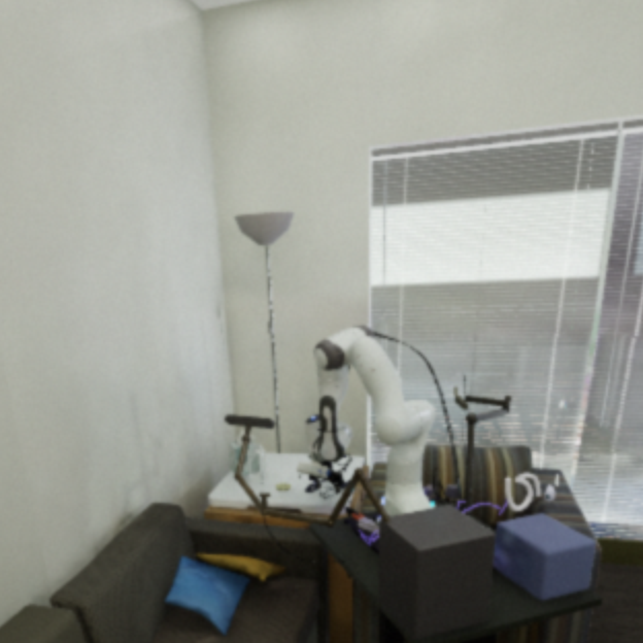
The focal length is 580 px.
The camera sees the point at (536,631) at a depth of 2.11 m.
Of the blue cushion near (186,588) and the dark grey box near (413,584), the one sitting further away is the blue cushion.
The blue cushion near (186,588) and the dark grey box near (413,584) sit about 0.90 m from each other.
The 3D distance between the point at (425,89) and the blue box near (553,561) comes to 2.21 m.
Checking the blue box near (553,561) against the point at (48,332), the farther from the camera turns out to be the point at (48,332).
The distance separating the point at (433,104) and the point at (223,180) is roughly 1.04 m.
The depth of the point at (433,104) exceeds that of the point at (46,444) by 1.34 m.
